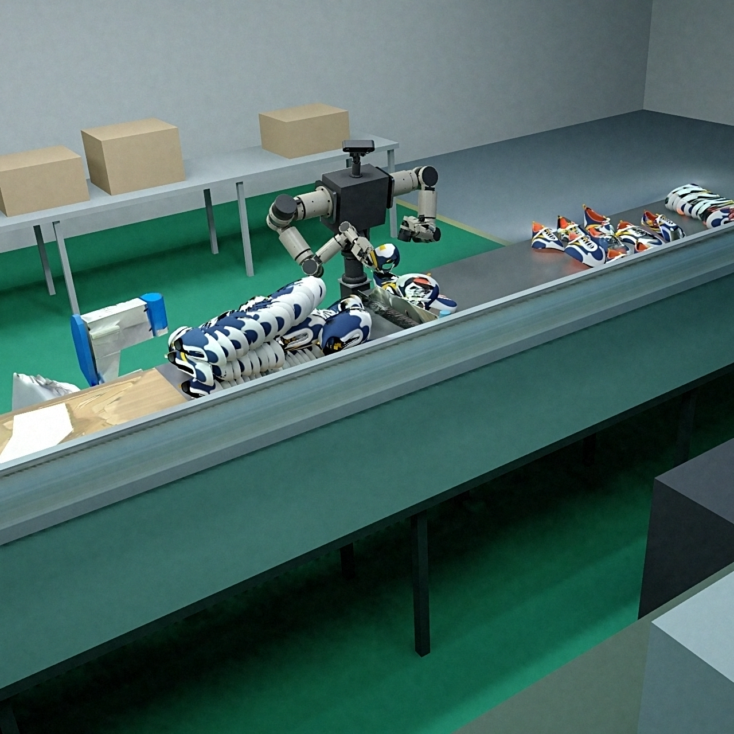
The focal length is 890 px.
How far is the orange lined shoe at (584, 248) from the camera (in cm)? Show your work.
Real size ≈ 22.3 cm
Opposite edges: (568, 239), (606, 261)
Size in the image = √((606 - 568)² + (261 - 239)²) = 44 px
Distance = focal length × real size / size in the image = 890 × 22.3 / 44 = 451.1 cm
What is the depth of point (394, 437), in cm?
329.1
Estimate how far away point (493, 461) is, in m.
3.117
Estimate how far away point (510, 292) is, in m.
4.289
